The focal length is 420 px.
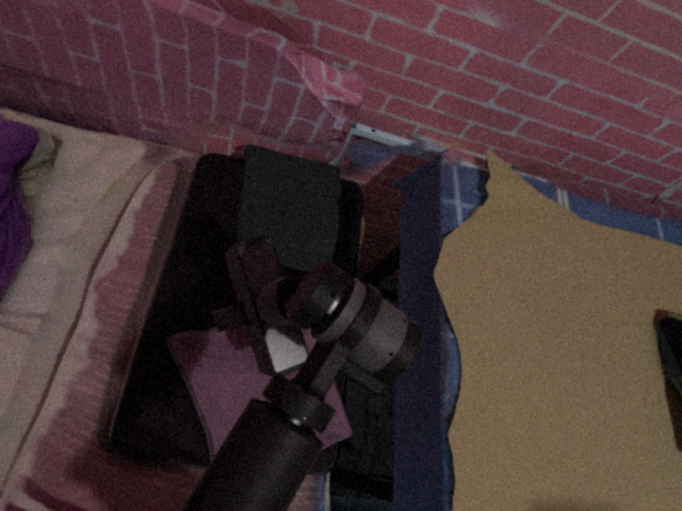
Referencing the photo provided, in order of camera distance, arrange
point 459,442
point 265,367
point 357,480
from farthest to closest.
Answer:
point 357,480
point 459,442
point 265,367

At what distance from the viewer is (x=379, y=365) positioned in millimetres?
335

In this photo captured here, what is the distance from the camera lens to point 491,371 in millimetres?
580

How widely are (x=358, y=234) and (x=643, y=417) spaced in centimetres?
52.8

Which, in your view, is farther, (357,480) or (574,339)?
(357,480)

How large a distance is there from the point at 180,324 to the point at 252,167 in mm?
296

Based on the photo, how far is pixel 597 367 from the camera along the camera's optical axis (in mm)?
640

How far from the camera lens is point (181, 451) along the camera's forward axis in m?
0.573

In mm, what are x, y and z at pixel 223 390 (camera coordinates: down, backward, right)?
(192, -601, -167)

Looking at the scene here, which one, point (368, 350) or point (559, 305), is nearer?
point (368, 350)

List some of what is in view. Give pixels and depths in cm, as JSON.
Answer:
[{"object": "dark rectangular slab", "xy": [210, 230], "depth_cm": 68.8}]

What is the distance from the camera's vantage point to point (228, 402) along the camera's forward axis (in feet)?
1.960

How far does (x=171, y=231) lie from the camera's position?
2.268 feet

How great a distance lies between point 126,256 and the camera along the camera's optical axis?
0.670 meters

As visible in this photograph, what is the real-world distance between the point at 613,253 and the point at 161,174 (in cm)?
80.4

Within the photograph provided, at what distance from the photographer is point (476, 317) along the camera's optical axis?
60.5 cm

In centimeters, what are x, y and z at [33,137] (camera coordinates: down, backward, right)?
(-19.8, -71.0, -51.6)

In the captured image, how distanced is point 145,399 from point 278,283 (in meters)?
0.338
